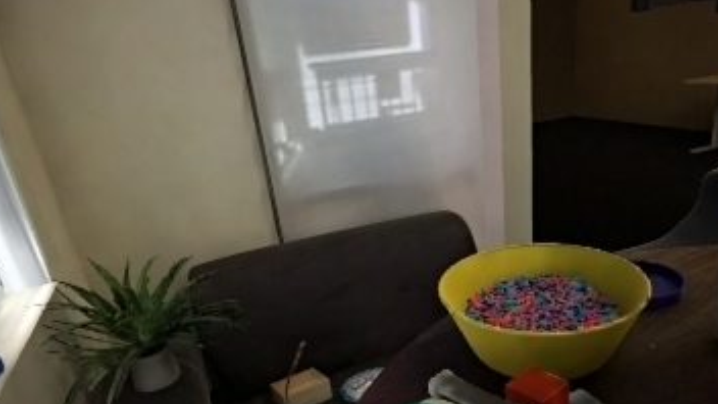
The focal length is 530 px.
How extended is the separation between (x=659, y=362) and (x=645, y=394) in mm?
49

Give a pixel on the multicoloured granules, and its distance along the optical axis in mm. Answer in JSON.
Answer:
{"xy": [490, 309], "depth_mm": 472}

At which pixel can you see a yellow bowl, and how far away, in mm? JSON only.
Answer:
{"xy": [551, 358], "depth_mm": 369}

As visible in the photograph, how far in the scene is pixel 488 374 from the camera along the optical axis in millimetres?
423

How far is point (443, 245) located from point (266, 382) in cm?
73.1

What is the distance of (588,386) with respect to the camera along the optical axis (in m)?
0.387

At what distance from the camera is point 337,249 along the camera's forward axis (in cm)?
172.4

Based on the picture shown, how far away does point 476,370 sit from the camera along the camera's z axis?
43.2 cm

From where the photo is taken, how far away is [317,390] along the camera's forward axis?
146.3cm

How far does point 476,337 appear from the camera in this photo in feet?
1.308

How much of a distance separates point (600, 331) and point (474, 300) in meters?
0.143

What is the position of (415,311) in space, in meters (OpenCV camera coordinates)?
(0.190, 0.375, 1.720)

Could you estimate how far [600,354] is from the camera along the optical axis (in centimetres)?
37.5

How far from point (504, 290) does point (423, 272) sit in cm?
126.8

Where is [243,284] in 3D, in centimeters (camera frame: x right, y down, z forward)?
(-34.8, 26.6, 163.8)

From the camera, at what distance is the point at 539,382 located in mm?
314

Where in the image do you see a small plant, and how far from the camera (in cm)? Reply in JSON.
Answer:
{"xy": [147, 356], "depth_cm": 127.2}
